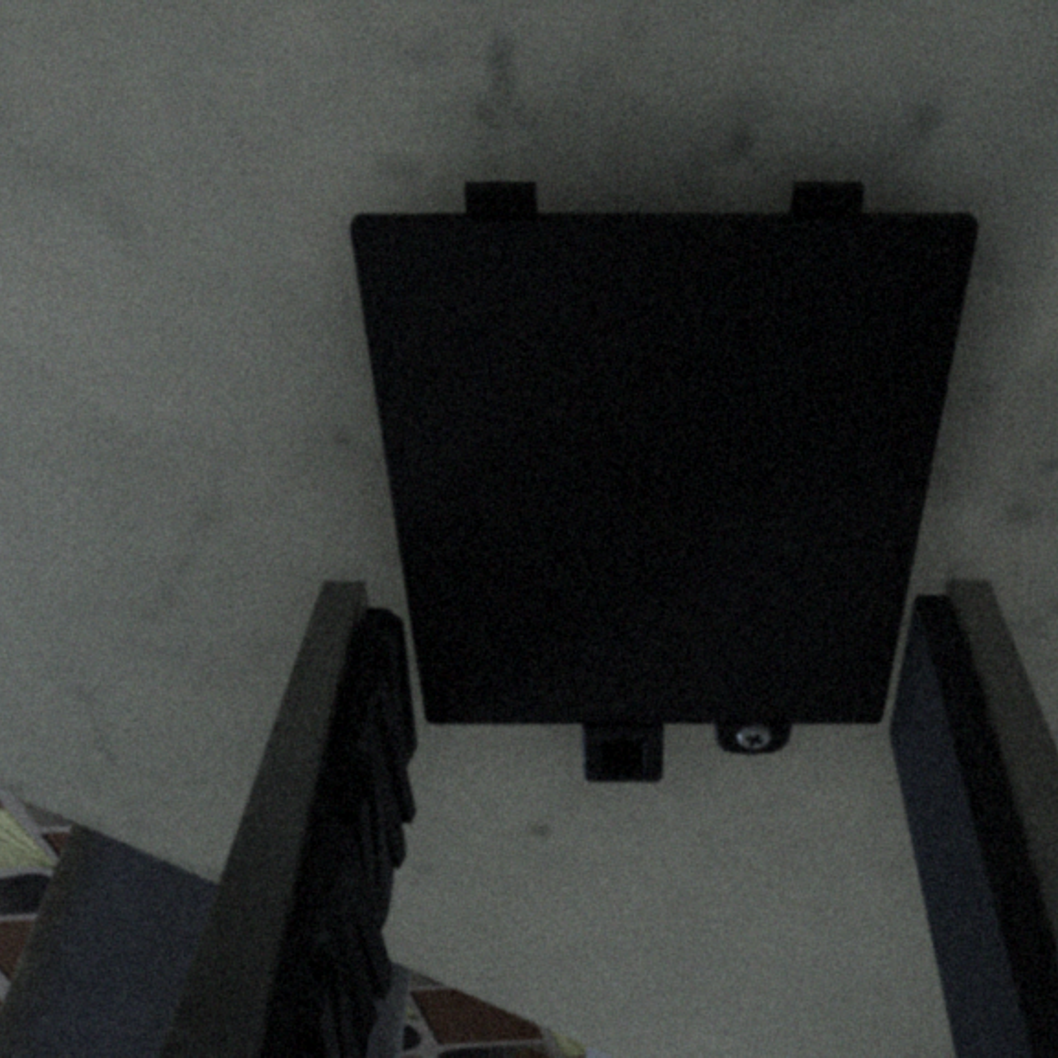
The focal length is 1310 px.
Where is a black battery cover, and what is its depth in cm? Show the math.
Position in the image: (750, 524)
Edges: (389, 482), (929, 482)
Apparent size = 929 − 389 = 540 px
True size ≈ 4.4 cm
Depth = focal length × true size / apparent size = 1310 × 4.4 / 540 = 10.7 cm
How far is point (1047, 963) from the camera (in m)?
0.089
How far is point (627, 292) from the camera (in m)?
0.096
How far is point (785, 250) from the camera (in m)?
0.094
